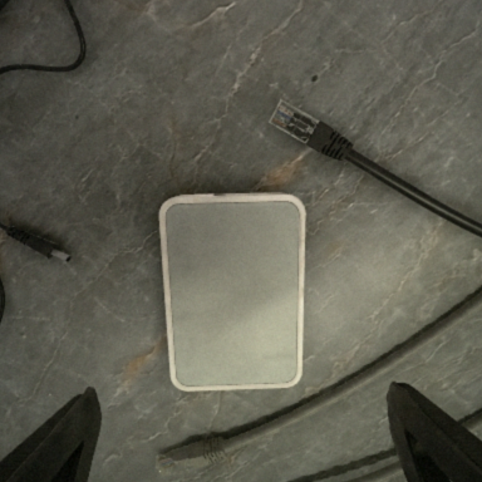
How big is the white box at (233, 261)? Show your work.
Real size ≈ 10.2 cm
Opposite edges: (231, 193), (238, 389)
Apparent size = sqrt((238 - 231)^2 + (389 - 193)^2) = 196 px
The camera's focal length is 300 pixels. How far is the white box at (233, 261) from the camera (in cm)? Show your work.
Depth = focal length * real size / apparent size = 300 * 10.2 / 196 = 15.6 cm
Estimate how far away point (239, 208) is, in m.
0.141
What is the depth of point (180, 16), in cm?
14.5
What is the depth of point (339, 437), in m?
0.192
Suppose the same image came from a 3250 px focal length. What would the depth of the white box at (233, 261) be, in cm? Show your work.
Depth = focal length * real size / apparent size = 3250 * 10.2 / 196 = 169.1 cm
